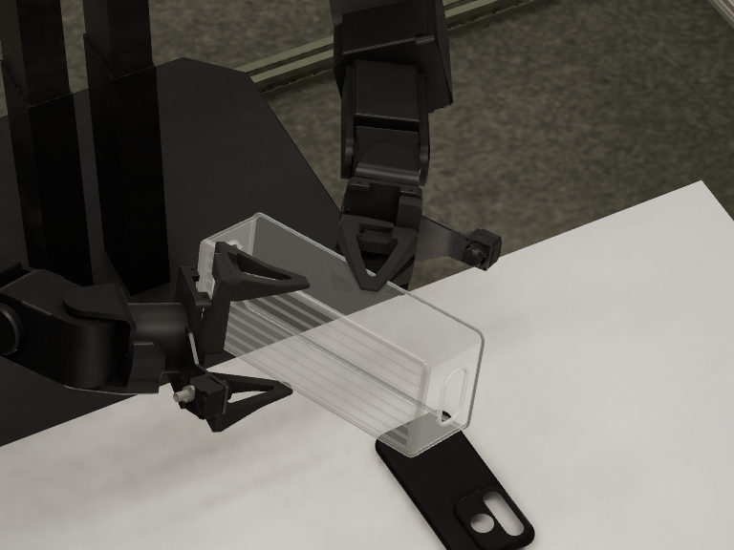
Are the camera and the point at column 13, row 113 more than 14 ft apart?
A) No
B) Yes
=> A) No
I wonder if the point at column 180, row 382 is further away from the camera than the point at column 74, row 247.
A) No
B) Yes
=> A) No
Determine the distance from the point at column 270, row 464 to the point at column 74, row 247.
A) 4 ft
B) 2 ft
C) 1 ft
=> B) 2 ft
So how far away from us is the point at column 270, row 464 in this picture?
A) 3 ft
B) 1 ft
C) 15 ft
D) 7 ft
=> D) 7 ft
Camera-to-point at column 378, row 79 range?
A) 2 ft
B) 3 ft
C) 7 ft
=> C) 7 ft
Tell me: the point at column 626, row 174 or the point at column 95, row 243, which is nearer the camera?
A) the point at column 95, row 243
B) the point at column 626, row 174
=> A) the point at column 95, row 243
